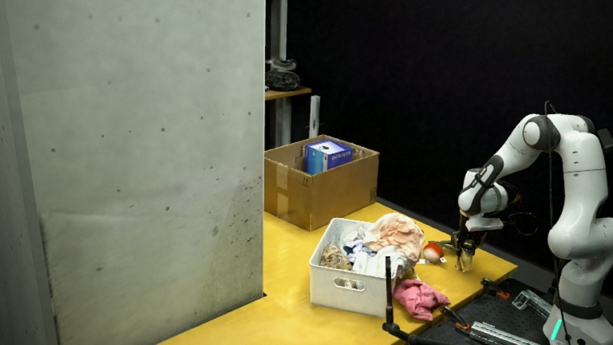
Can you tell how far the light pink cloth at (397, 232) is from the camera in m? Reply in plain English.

Around 1.98 m.

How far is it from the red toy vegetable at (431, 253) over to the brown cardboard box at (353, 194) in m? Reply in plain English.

~0.52 m

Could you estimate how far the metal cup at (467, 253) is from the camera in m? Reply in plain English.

2.18 m from the camera.

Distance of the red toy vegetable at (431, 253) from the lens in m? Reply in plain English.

Roughly 2.24 m from the viewpoint.

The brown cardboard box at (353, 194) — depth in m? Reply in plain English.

It's about 2.61 m away.

